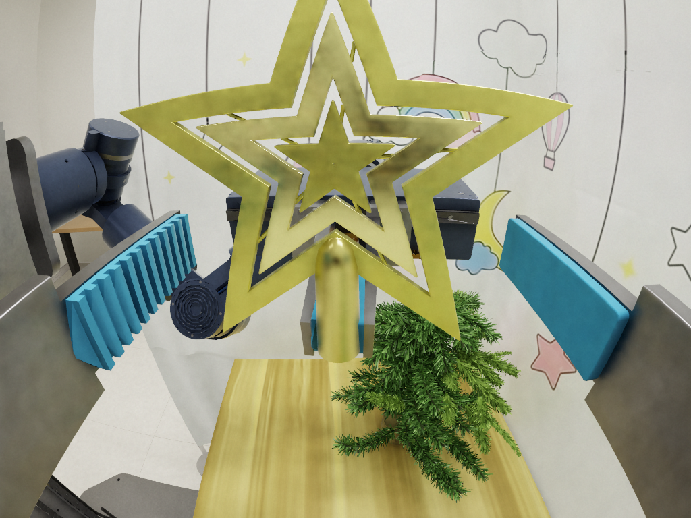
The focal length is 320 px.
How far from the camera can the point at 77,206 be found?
0.321 metres

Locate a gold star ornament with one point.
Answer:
[339,299]

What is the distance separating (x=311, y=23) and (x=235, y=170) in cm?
4.8

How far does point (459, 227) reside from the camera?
0.631ft

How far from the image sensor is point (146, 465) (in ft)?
3.322

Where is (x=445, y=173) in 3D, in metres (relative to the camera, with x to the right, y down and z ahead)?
(0.028, -0.024, 0.086)

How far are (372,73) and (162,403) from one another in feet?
5.796

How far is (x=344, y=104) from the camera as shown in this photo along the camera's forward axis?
8.0 centimetres

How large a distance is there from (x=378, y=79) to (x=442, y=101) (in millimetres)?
18

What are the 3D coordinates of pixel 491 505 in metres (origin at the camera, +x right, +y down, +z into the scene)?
(0.252, 0.426, 0.399)

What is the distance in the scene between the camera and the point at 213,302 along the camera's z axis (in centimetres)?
35.3

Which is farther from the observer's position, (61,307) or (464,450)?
(464,450)

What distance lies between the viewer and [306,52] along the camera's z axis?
74mm

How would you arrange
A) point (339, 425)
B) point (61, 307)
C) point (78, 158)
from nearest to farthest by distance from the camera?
point (61, 307)
point (78, 158)
point (339, 425)

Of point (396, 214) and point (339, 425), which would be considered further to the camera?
point (339, 425)

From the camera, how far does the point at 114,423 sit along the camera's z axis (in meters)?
1.162

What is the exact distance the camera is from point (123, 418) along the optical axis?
3.957ft

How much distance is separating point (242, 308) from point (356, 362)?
26.50 inches
